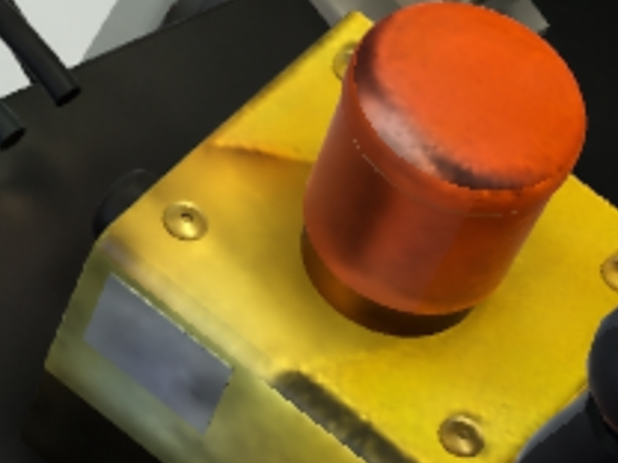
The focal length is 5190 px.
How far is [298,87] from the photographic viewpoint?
838 mm

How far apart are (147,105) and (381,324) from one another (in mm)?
102

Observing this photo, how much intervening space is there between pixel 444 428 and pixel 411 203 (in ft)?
0.134

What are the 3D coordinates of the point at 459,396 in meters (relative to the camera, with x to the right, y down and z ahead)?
(0.023, 0.026, 0.809)

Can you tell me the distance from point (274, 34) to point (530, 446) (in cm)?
40.3

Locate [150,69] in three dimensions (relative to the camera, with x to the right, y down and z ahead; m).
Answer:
(-0.028, -0.028, 0.902)

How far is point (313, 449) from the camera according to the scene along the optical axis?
80.5 centimetres

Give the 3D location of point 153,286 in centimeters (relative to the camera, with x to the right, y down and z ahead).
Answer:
(-2.4, 0.9, 80.8)

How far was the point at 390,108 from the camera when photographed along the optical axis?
30.75 inches

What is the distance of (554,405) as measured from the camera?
0.813 meters

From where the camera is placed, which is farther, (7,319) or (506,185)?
(7,319)

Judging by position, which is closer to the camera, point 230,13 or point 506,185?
point 506,185

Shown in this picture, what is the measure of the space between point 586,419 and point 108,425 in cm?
32.8

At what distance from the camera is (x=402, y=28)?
792 mm

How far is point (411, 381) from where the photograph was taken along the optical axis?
80.8 cm

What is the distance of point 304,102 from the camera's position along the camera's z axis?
2.743 feet

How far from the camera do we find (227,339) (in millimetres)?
805

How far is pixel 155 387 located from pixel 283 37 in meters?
0.115

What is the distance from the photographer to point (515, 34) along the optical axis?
0.797 meters

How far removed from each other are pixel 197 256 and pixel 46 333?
2.35 inches
